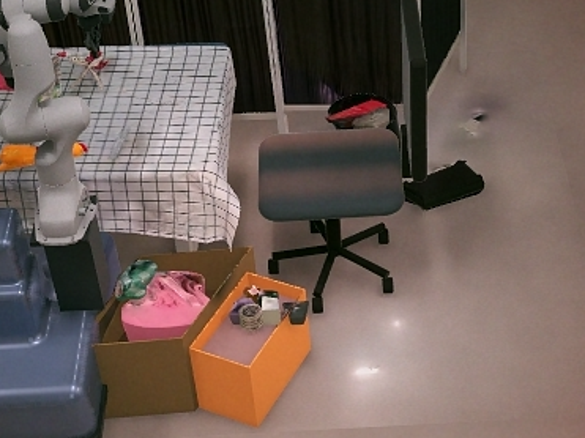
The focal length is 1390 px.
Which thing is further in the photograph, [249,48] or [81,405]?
[249,48]

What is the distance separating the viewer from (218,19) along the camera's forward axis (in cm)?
497.0

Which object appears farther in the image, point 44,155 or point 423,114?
point 423,114

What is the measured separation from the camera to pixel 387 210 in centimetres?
439.0

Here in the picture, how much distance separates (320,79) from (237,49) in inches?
13.11

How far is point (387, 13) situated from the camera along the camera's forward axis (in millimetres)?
4988

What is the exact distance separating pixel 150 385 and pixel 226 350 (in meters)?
0.26

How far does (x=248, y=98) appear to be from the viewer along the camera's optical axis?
5.20 m

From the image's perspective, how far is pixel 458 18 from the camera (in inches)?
216.28

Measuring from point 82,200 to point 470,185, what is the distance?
162.2 cm

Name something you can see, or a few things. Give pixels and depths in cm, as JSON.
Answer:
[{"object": "office chair", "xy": [365, 180], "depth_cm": 447.9}, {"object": "orange rubber chicken", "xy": [8, 159], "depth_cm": 424.1}, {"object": "black case", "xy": [454, 177], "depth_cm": 506.1}]

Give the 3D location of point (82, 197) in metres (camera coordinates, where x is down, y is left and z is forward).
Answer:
(-0.062, 0.610, 4.016)

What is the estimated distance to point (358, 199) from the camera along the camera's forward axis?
440.9cm

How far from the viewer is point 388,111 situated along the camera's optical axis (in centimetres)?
496.8

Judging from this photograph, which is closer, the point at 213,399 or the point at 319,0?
the point at 213,399

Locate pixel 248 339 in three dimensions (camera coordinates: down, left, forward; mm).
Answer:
(374, 137, 4296)

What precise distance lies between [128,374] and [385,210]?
954 mm

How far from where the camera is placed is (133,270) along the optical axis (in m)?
4.40
